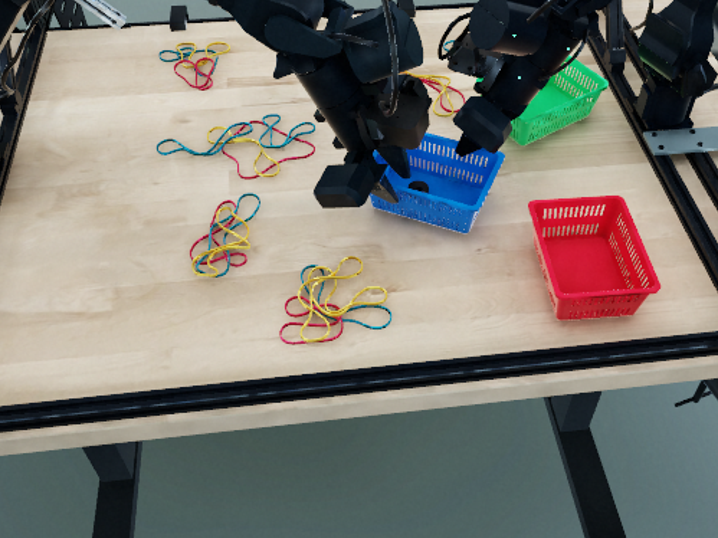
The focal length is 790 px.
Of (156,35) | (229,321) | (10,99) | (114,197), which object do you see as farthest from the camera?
(156,35)

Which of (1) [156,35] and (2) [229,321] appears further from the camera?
(1) [156,35]

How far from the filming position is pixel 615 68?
3.809 feet

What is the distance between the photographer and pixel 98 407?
0.794 metres

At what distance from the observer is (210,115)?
3.758ft

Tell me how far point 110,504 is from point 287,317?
878 mm

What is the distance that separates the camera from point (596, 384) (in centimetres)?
84.1

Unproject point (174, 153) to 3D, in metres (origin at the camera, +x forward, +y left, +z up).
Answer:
(1.091, 0.249, 0.156)

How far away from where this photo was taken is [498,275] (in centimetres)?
92.7

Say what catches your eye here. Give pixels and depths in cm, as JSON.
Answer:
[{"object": "red basket", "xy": [589, 275], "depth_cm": 92.0}]

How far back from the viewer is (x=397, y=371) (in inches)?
32.25

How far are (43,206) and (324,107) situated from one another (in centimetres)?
41.5

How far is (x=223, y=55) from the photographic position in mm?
1248

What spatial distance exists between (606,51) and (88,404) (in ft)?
2.844

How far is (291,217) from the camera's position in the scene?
1001 millimetres

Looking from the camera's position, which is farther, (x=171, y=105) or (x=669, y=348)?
(x=171, y=105)

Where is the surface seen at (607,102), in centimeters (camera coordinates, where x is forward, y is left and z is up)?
(115.0, -36.4, 24.3)

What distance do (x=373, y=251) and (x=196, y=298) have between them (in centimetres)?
21.5
